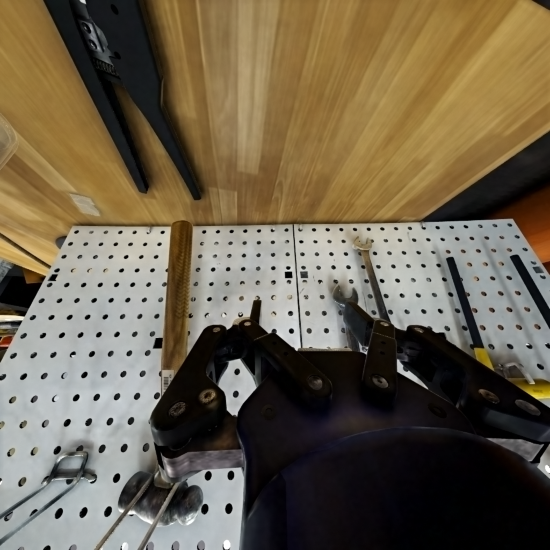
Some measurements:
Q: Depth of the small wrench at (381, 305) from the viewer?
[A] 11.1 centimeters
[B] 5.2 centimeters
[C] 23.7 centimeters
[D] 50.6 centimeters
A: C
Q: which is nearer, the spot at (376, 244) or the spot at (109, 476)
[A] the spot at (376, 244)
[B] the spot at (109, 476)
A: B
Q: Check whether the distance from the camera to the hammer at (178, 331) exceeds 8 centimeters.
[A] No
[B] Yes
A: B
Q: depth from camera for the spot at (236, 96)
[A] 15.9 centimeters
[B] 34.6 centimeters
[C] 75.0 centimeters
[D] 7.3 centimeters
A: A
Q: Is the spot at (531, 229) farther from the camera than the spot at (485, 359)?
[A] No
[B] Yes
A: B
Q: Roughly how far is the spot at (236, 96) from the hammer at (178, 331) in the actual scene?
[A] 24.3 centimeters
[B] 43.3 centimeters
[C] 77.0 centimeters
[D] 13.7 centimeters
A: A
